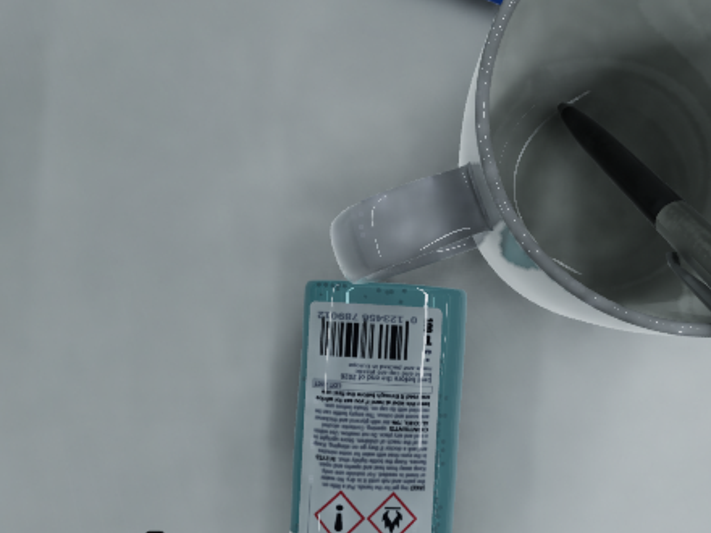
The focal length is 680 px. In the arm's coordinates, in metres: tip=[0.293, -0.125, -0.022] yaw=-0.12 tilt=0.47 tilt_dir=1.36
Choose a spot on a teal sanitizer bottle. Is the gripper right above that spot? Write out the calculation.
Teal sanitizer bottle: at (377, 375)
Where the gripper would land: (426, 431)
Gap right in the picture ≈ -0.014 m
Gap up in the picture ≈ 0.016 m
Picture right, in the arm's axes = (cos(yaw), sin(yaw)) = (cos(-0.12), sin(-0.12)) = (0.993, -0.120)
Picture up, in the arm's axes = (-sin(yaw), cos(yaw)) = (0.120, 0.993)
Move = gap right × picture right + gap up × picture up = -0.014 × (0.993, -0.120) + 0.016 × (0.120, 0.993) = (-0.012, 0.018) m
Goal = tip + move = (0.293, -0.125) + (-0.012, 0.018) = (0.281, -0.107) m
Distance to move = √((-0.012)² + 0.018²) = 0.022 m
Lined up (within 0.02 m)? 0.022 ≥ 0.02, so no
